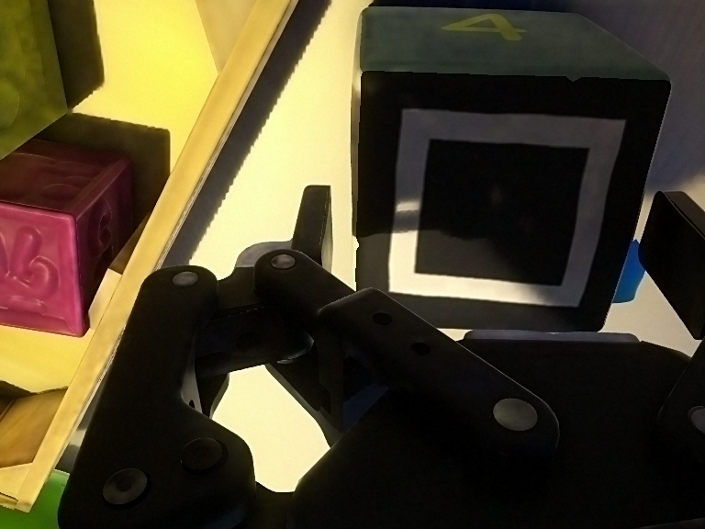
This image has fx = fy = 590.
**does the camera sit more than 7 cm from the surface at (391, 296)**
yep

